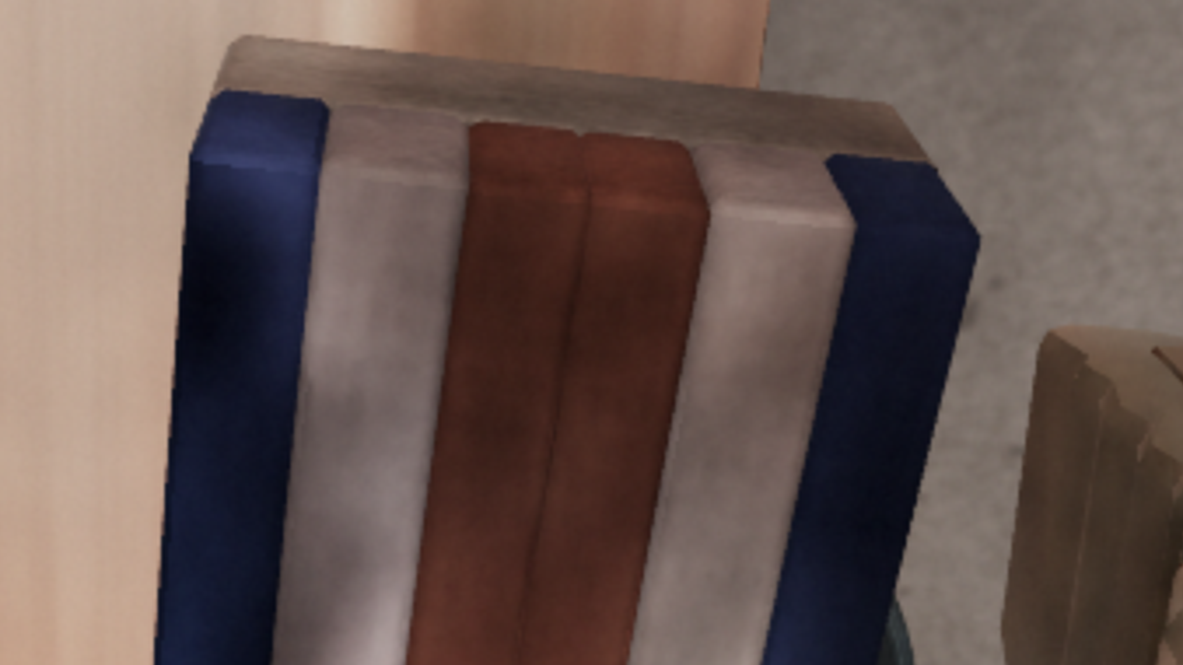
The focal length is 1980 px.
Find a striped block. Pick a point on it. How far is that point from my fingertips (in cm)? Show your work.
Where the fingertips would meet: at (385, 454), depth ~ 12.1 cm
Striped block: at (407, 621), depth ~ 15.4 cm
Forward = object depth - fingertip depth = 15.4 - 12.1 = 3.3 cm
Right of the fingertips ~ 0.1 cm
Down from the fingertips ~ 1.5 cm
Straight-line distance = sqrt(forward**2 + right**2 + down**2) = sqrt(3.3**2 + 0.1**2 + 1.5**2) = 3.6 cm
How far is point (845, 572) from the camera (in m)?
0.152
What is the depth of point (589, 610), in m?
0.153
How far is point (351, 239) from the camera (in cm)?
14.1
